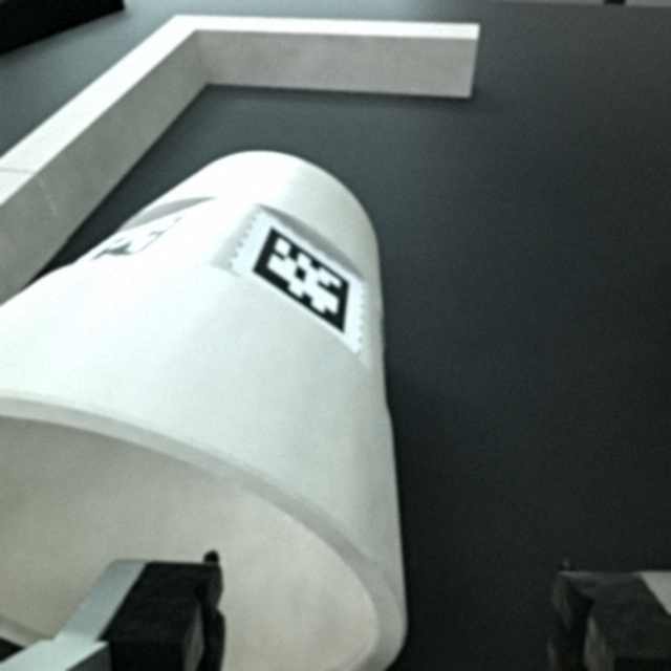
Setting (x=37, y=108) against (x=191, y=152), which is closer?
(x=191, y=152)

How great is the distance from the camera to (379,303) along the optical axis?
0.402 feet

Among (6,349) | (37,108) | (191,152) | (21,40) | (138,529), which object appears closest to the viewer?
(6,349)

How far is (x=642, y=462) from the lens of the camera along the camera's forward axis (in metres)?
0.14

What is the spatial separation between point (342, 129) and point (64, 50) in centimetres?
22.5

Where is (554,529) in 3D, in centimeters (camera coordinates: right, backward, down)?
(5.2, -13.1, 4.7)

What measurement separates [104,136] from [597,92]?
0.25m

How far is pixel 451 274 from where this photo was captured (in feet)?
0.65

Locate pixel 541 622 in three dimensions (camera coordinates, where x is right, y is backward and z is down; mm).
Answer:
(44, -118, 62)

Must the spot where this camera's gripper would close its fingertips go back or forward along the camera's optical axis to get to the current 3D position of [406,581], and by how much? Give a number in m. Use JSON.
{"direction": "forward", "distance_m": 0.047}

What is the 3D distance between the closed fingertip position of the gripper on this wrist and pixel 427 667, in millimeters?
47

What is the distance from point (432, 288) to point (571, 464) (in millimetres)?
75

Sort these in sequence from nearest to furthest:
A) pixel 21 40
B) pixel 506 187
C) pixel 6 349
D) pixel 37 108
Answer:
pixel 6 349 → pixel 506 187 → pixel 37 108 → pixel 21 40

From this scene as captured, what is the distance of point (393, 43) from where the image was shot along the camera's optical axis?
0.924 feet

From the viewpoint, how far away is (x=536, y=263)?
0.20m

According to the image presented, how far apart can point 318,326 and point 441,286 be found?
0.377ft

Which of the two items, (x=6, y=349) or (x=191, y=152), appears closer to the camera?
(x=6, y=349)

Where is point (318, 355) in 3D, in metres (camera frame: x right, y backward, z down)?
(-0.003, -0.080, 0.003)

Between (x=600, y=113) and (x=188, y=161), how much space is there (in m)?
0.21

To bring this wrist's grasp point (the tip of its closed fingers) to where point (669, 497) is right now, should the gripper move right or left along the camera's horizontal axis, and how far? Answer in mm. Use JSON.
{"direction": "right", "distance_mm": 76}

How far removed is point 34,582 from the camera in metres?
0.11

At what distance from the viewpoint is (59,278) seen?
0.268 feet

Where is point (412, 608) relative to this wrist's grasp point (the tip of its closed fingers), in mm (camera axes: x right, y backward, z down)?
(10, -43, 22)

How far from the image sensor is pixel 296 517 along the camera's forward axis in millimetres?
62

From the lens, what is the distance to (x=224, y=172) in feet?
0.41

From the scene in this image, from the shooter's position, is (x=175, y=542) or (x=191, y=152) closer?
(x=175, y=542)

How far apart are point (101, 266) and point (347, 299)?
44 mm
